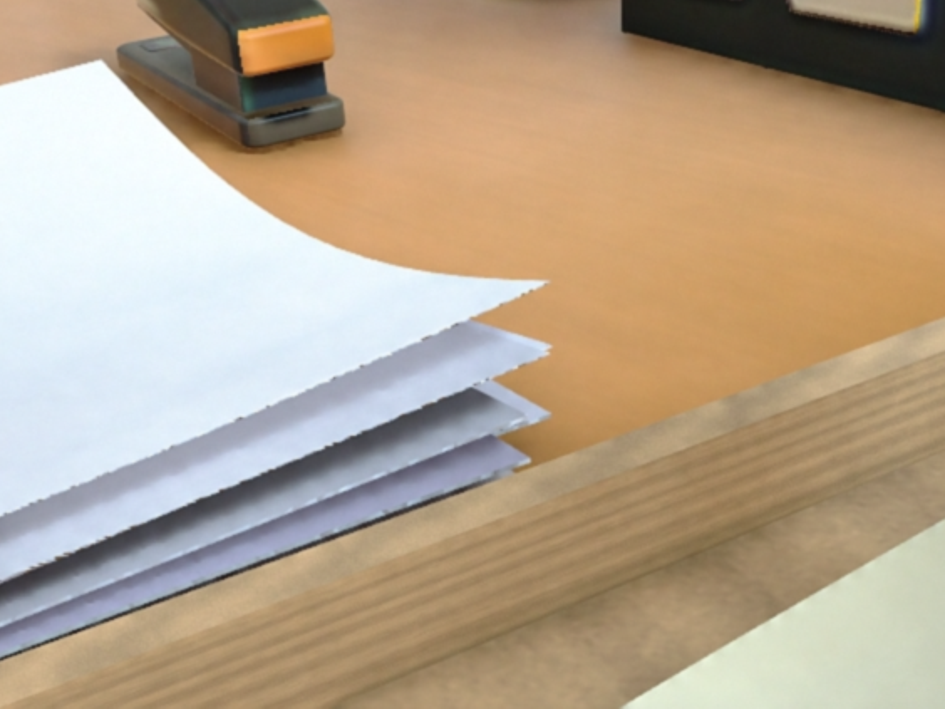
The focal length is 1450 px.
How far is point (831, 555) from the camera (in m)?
0.19
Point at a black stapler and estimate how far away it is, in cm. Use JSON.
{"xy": [223, 69], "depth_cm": 40.6}
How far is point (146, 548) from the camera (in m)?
0.19
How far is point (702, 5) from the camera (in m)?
0.46
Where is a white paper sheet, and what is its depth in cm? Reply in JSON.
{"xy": [151, 336], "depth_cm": 25.2}
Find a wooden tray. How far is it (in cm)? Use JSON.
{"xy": [263, 631], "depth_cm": 16.4}
